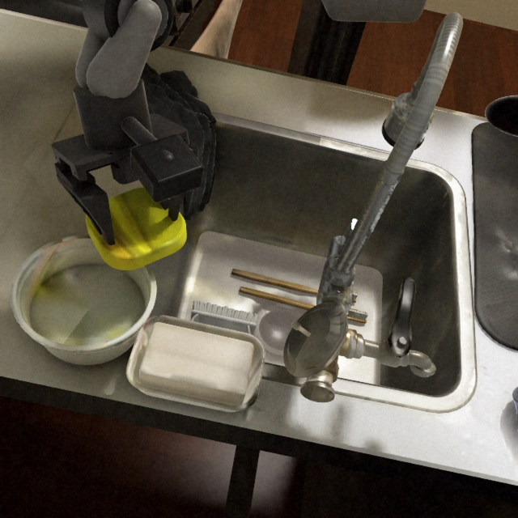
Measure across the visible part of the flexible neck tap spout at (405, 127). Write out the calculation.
True size ≈ 23.6 cm
Endpoints: (334, 282), (458, 13)
Size in the image = √((458 − 334)² + (282 − 13)²) = 296 px
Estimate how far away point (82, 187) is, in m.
0.516
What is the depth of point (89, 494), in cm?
141.1
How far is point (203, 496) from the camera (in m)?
1.446
